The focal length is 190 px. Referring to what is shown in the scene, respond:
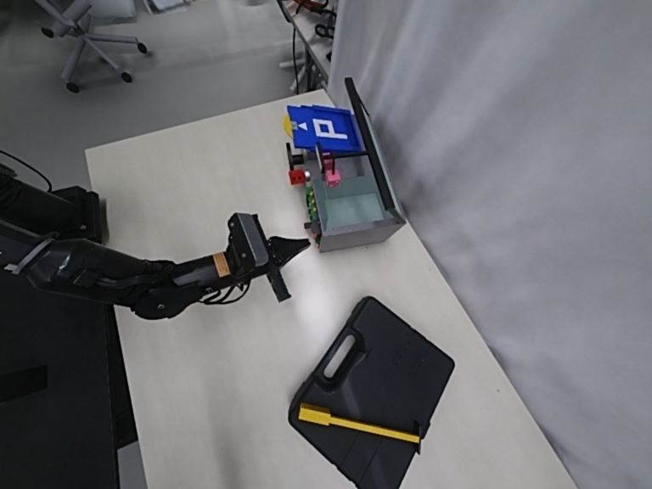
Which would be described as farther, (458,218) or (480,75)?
(458,218)

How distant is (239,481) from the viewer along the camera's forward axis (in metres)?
0.339

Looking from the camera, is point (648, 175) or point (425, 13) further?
point (425, 13)

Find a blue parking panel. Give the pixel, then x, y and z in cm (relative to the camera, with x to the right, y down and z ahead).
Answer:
(309, 132), at (-3.4, -22.7, 39.1)

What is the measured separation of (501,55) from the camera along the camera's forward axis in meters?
0.239

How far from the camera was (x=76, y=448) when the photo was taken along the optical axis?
1.062ft

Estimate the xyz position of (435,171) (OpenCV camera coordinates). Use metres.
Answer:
(0.222, -0.148, 0.391)

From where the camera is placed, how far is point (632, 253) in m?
0.206

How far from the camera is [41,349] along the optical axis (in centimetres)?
35.9

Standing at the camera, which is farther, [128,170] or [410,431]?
[128,170]

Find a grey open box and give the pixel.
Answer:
(373, 190)

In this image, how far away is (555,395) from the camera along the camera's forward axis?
345 millimetres

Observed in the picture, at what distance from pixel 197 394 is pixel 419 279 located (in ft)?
1.750

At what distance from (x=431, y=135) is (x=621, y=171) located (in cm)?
23.8

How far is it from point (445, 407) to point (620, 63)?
55.0 centimetres

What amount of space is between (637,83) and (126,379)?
106.0 cm

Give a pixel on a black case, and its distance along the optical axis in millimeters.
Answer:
(395,364), 363 millimeters

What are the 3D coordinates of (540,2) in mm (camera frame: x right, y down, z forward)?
(221, -249, 198)

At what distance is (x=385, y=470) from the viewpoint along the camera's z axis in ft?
1.032

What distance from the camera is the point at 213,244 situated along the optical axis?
461mm
